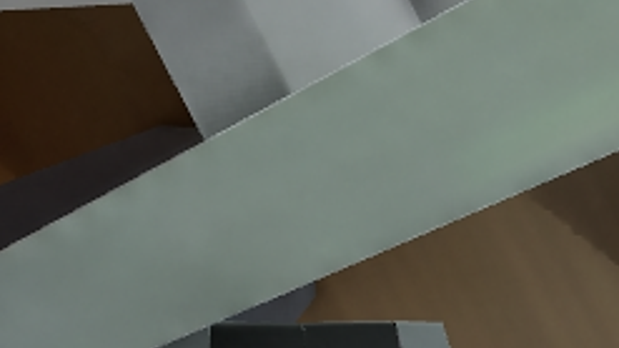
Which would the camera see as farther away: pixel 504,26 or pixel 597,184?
pixel 597,184
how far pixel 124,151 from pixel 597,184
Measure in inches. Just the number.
13.8
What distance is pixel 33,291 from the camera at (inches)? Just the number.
3.0
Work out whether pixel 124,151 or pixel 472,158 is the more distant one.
pixel 124,151
